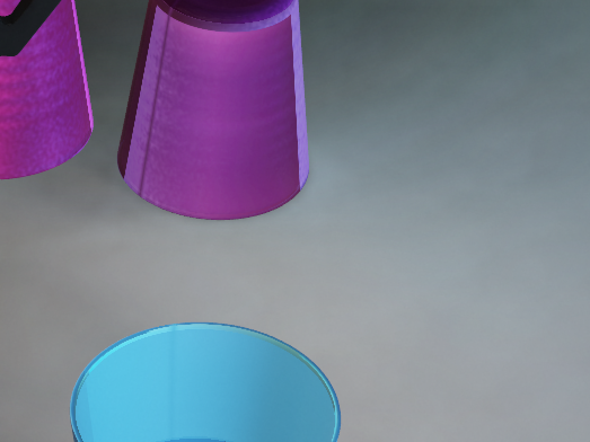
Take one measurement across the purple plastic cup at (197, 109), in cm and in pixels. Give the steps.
Physical span ≈ 6.8 cm
Edge pixels: (126, 109), (305, 109)
Apparent span = 305 − 126 = 179 px
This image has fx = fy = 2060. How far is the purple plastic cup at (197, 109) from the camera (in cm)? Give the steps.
Distance = focal length × physical span ÷ apparent span = 2060 × 6.8 ÷ 179 = 78.3 cm
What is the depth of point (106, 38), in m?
0.873
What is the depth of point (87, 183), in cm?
79.0
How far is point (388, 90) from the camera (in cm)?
86.2
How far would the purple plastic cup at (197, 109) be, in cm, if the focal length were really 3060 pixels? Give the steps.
Distance = focal length × physical span ÷ apparent span = 3060 × 6.8 ÷ 179 = 116.2 cm
